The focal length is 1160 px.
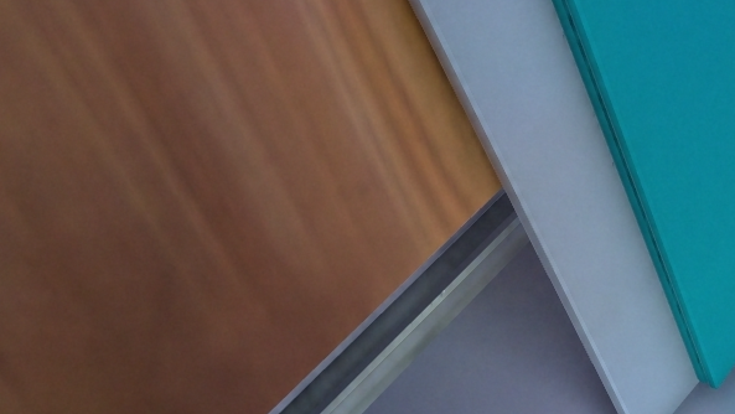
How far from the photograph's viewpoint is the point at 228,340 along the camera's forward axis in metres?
0.127

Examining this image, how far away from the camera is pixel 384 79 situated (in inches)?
5.06

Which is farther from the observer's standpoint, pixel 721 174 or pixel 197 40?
pixel 721 174

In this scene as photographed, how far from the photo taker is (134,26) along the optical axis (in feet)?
0.344

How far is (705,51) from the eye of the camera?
0.157 meters

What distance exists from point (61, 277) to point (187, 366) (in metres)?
0.020

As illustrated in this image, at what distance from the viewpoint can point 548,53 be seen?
0.141m

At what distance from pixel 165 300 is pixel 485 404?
0.109 metres

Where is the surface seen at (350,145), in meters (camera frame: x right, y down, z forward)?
(-0.002, -0.007, 0.129)

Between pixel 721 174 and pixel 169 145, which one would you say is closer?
pixel 169 145

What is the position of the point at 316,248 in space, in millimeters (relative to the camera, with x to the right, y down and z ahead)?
(-6, 5, 131)

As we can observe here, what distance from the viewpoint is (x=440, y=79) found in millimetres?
135

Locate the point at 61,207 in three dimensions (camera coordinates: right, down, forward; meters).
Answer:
(-0.028, 0.000, 0.107)

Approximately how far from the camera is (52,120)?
10.3 cm

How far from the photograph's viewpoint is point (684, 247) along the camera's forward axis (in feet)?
0.569

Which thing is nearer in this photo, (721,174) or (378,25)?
(378,25)

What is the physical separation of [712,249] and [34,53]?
117 mm

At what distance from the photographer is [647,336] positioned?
0.608 feet

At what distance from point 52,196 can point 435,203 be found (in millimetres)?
52
